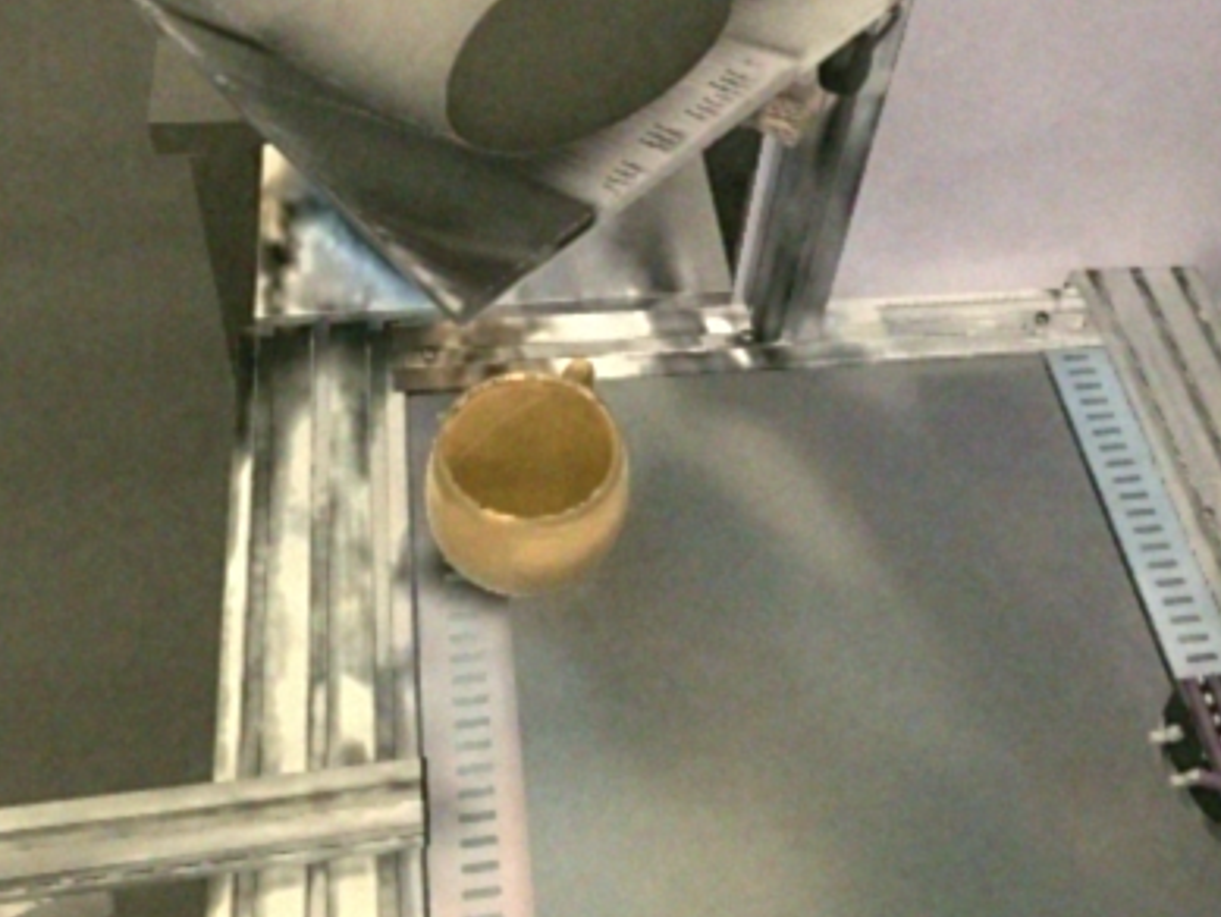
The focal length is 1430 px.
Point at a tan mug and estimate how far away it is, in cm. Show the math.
Location: (494, 494)
Edge pixels: (502, 376), (551, 593)
Apparent size = sqrt((551 - 502)**2 + (593 - 376)**2) = 222 px
True size ~ 10.8 cm
Depth = focal length * true size / apparent size = 1430 * 10.8 / 222 = 69.6 cm
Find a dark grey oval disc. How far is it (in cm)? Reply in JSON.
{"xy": [604, 64], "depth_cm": 40.7}
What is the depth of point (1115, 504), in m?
0.809
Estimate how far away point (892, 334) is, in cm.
88.7
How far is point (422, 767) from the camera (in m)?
0.628
